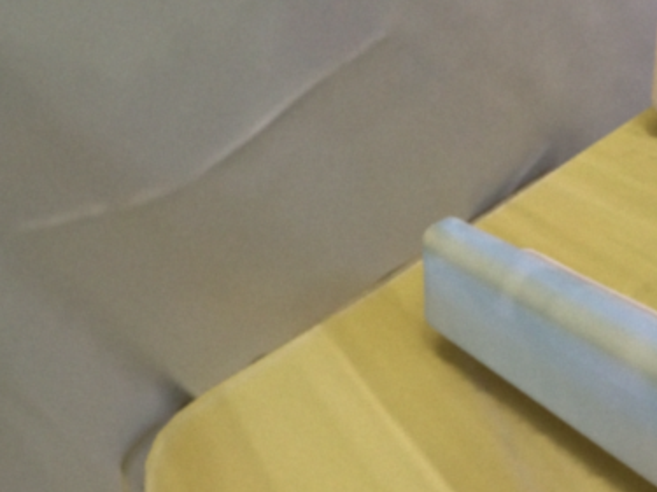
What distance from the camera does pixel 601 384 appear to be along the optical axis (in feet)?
0.77

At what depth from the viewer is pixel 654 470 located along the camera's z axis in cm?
22.9

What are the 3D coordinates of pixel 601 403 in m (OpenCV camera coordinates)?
(0.109, 0.061, 0.238)

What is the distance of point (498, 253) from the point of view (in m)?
0.27

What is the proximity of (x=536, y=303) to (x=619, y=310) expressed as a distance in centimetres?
3.0

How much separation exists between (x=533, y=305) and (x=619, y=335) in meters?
0.04

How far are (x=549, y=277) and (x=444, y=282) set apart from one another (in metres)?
0.06

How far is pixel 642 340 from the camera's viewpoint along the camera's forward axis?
0.714ft

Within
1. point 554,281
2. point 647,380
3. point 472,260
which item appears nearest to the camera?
point 647,380

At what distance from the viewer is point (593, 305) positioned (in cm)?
23.5

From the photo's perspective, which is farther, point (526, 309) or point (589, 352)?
point (526, 309)

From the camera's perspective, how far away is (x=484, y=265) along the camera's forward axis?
269mm

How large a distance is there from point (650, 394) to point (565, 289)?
1.91 inches

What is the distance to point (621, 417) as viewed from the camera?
0.23 metres

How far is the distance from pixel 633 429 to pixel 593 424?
1.9 centimetres

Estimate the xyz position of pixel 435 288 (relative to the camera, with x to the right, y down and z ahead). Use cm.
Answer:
(5.7, 2.1, 30.3)

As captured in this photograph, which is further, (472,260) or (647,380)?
(472,260)

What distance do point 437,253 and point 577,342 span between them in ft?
0.25

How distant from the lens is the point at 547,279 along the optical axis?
0.25 meters

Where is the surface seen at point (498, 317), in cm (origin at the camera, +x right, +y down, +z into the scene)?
(7.9, 3.2, 27.1)

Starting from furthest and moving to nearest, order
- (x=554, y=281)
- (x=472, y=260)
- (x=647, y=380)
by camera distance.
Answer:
(x=472, y=260) > (x=554, y=281) > (x=647, y=380)

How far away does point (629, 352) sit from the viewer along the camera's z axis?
8.61 inches
